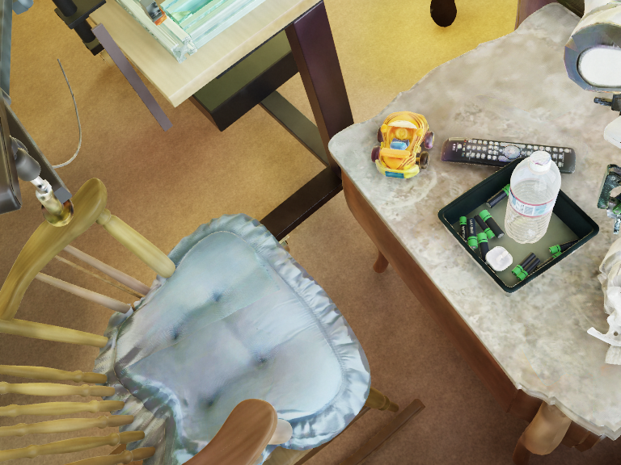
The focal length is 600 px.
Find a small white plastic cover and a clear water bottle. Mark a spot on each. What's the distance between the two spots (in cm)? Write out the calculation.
Small white plastic cover: at (496, 255), depth ≈ 91.8 cm
Clear water bottle: at (538, 203), depth ≈ 81.2 cm
Offset across the image ≈ 7.8 cm
Depth offset = 91.8 - 81.2 = 10.6 cm
Distance = sqrt(offset across the image^2 + depth offset^2) = sqrt(7.8^2 + 10.6^2) = 13.2 cm
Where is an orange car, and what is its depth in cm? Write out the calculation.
Location: (393, 151)
Edge pixels: (394, 178), (410, 112)
Size in pixels = sqrt((410 - 394)^2 + (178 - 112)^2) = 68 px
Real size ≈ 11.8 cm
Distance = focal length * real size / size in pixels = 600 * 11.8 / 68 = 104.1 cm
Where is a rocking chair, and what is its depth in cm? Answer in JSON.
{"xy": [14, 291], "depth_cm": 98.4}
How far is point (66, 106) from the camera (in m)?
2.13
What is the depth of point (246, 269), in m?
1.14
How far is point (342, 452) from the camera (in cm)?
139.9
